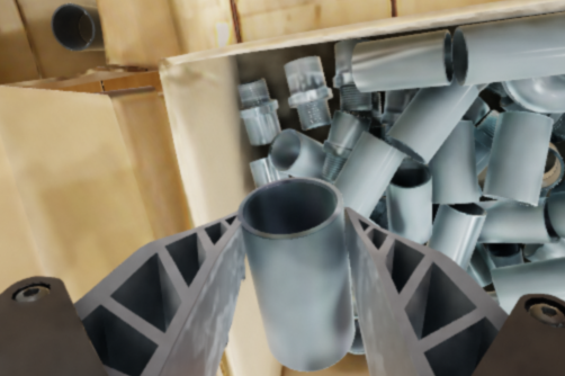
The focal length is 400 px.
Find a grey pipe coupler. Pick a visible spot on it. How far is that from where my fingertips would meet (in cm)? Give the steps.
Where the fingertips would meet: at (298, 232), depth ~ 12.2 cm
Grey pipe coupler: at (555, 38), depth ~ 17.3 cm
Ahead = object depth - fingertip depth = 17.3 - 12.2 = 5.1 cm
Right of the fingertips ~ 11.1 cm
Down from the fingertips ~ -7.3 cm
Distance = sqrt(ahead**2 + right**2 + down**2) = sqrt(5.1**2 + 11.1**2 + (-7.3)**2) = 14.2 cm
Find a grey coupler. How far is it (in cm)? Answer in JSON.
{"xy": [311, 274], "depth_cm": 9.8}
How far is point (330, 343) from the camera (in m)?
0.111
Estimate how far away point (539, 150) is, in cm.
21.5
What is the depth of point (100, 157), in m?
0.163
